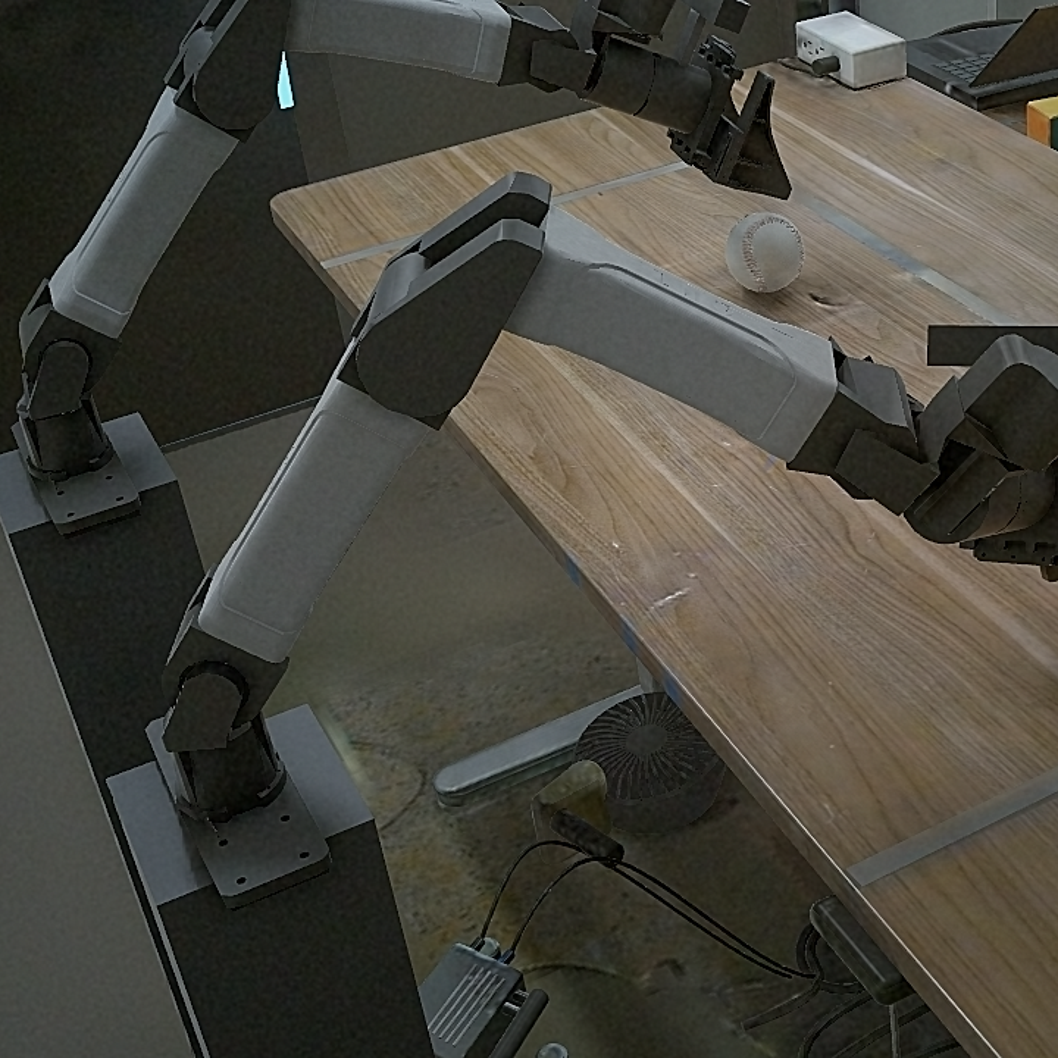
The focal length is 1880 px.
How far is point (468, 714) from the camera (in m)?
2.68
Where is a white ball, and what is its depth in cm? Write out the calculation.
Location: (760, 250)
Opposite edges: (764, 211), (764, 292)
Size in the image = 292 - 211 = 81 px
Actual size ≈ 7.3 cm
Distance from the camera = focal length × actual size / size in the image = 1880 × 7.3 / 81 = 169.4 cm
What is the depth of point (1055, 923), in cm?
105.7
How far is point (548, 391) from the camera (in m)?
1.63
